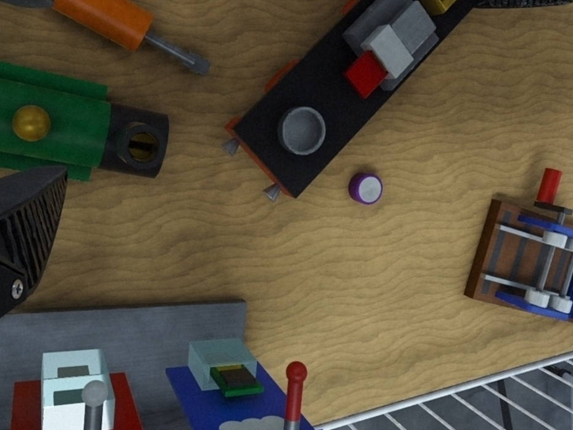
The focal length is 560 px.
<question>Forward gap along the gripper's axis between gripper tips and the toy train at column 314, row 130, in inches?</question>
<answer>3.3 in.</answer>
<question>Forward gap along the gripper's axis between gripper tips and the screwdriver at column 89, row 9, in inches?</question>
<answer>2.2 in.</answer>
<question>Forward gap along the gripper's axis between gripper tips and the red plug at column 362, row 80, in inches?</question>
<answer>3.2 in.</answer>
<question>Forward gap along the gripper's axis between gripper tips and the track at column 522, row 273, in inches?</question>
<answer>7.3 in.</answer>
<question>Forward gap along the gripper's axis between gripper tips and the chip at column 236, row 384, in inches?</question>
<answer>0.6 in.</answer>
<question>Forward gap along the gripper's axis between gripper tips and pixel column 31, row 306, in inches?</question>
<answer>2.3 in.</answer>
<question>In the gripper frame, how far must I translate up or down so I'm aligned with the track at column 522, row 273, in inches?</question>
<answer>4.8 in down.</answer>
